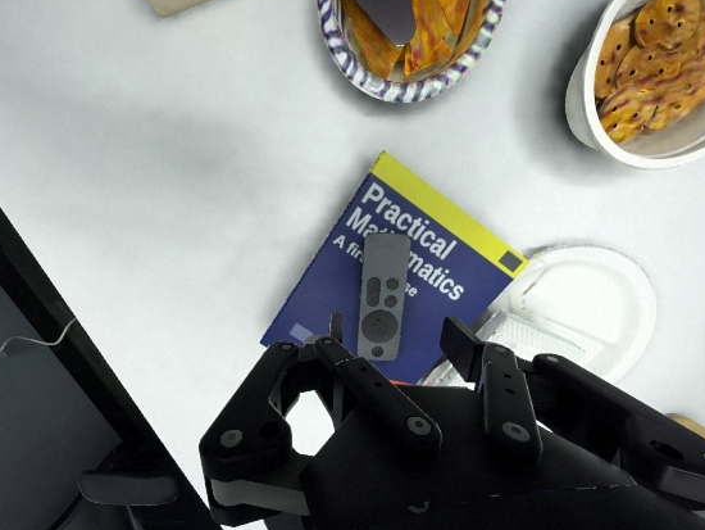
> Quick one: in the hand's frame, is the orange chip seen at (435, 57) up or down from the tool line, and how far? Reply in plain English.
A correction of 19.9 cm up.
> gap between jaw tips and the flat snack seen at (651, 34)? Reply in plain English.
Something like 32.1 cm.
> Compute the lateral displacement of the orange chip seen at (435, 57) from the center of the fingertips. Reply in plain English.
Close to 5.1 cm to the right.
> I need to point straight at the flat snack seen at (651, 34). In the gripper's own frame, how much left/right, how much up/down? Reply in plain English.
It's 21.6 cm to the right and 20.4 cm up.
